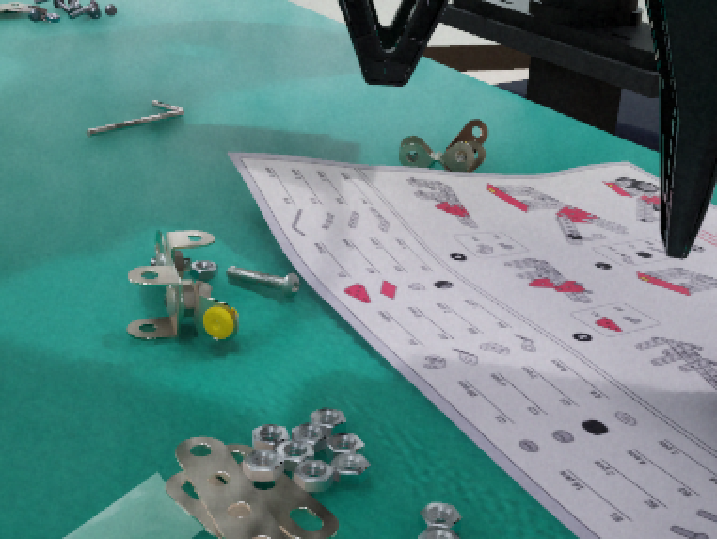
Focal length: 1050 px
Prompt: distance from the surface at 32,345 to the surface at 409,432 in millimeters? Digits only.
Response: 87

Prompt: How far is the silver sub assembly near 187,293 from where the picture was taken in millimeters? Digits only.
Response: 245

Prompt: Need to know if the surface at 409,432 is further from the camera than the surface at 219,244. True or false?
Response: false

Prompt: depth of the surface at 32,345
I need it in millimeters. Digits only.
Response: 240

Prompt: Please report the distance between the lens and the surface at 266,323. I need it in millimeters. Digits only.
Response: 257

